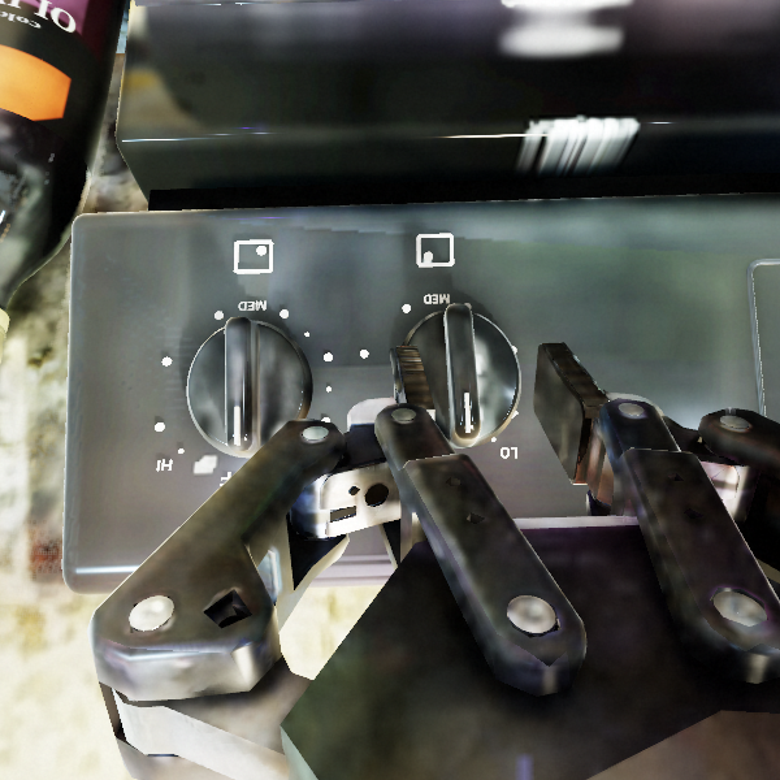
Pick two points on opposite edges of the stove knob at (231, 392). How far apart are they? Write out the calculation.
Real size ≈ 4.6 cm
Edge pixels: (193, 421), (298, 345)
Apparent size = √((298 - 193)² + (421 - 345)²) = 130 px
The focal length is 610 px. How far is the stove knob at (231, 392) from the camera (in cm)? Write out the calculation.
Depth = focal length · real size / apparent size = 610 · 4.6 / 130 = 21.6 cm
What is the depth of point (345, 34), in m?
0.305
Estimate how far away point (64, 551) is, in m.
0.225
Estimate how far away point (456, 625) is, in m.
0.079
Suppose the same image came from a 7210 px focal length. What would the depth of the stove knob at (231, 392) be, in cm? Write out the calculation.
Depth = focal length · real size / apparent size = 7210 · 4.6 / 130 = 255.1 cm
